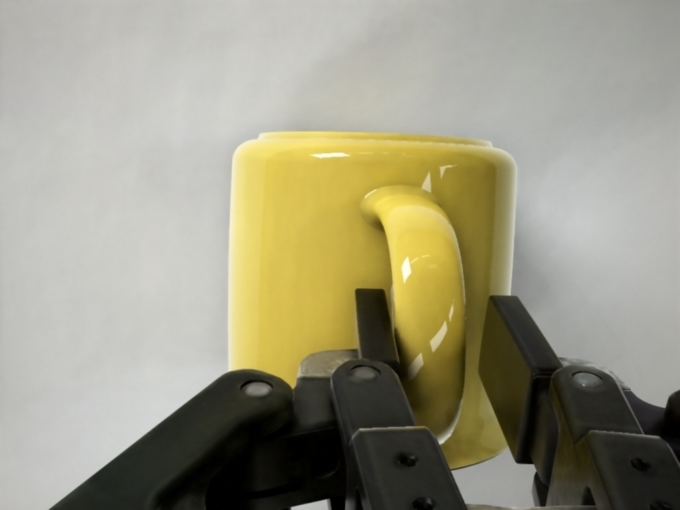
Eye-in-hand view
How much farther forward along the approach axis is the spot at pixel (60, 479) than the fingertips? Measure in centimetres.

8.1

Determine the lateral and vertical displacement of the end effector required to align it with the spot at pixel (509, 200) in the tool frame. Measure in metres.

0.026 to the right; 0.020 up

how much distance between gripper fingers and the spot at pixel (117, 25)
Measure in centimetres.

16.1

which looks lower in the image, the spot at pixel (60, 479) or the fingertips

the spot at pixel (60, 479)

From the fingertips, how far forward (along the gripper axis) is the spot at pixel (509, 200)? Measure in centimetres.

3.9

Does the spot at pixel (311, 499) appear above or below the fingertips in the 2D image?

below

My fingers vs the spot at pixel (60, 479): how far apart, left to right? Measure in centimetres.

13.0 to the left

